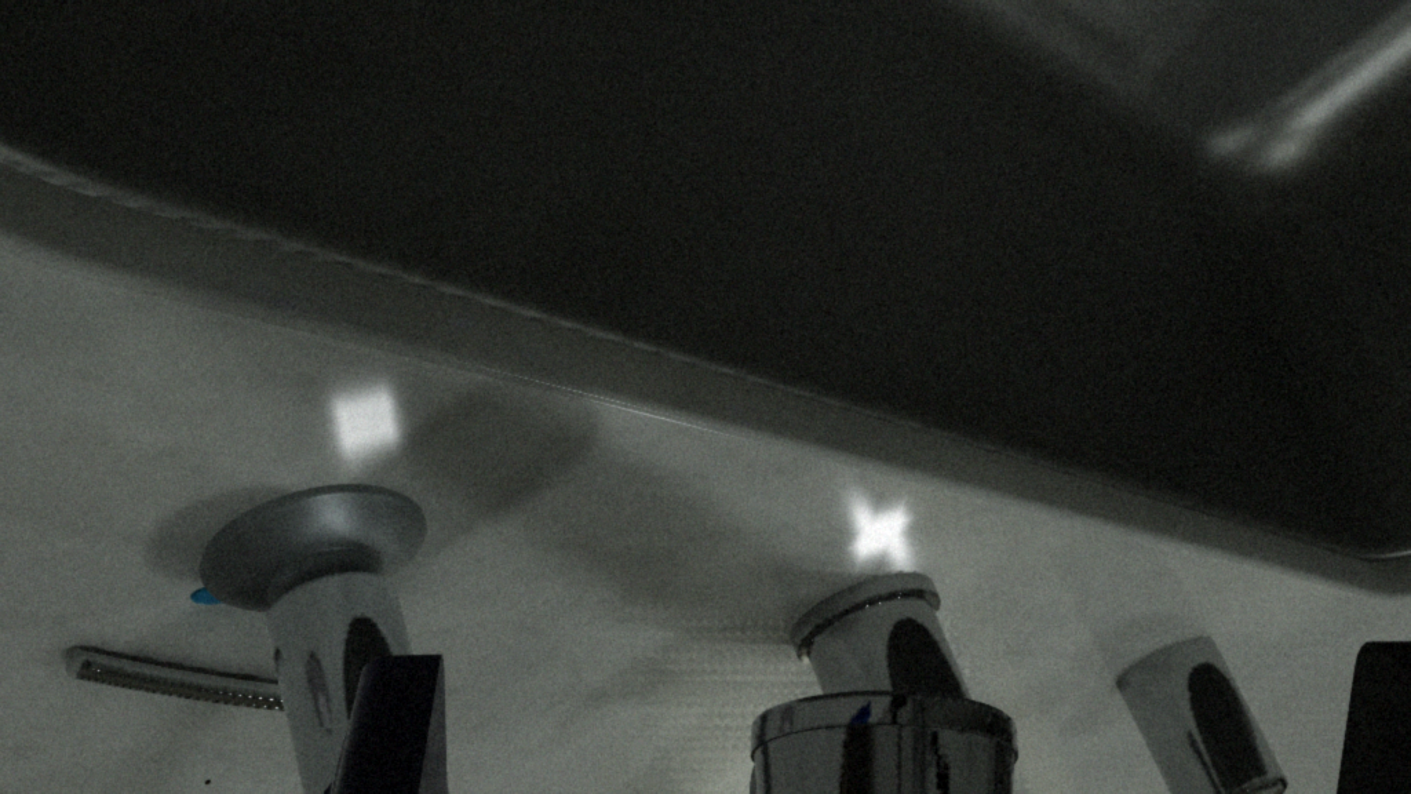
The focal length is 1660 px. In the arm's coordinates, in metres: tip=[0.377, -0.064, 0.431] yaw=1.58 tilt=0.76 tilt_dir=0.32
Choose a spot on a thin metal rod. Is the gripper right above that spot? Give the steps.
Thin metal rod: at (219, 687)
Spot straight below the gripper: above the image
Gap right in the image ~ -0.083 m
Gap up in the image ~ -0.233 m
Image right, in the arm's axes = (cos(yaw), sin(yaw)) = (cos(1.58), sin(1.58)) = (-0.009, 1.000)
Image up, in the arm's axes = (-sin(yaw), cos(yaw)) = (-1.000, -0.009)
Move = gap right * image right + gap up * image up = -0.083 * (-0.009, 1.000) + (-0.233) * (-1.000, -0.009) = (0.234, -0.081) m
New position = tip + move = (0.377, -0.064) + (0.234, -0.081) = (0.611, -0.145) m
Length of the move = sqrt(0.234**2 + (-0.081)**2) = 0.248 m
Lined up (within 0.02 m)? 0.248 >= 0.02, so no
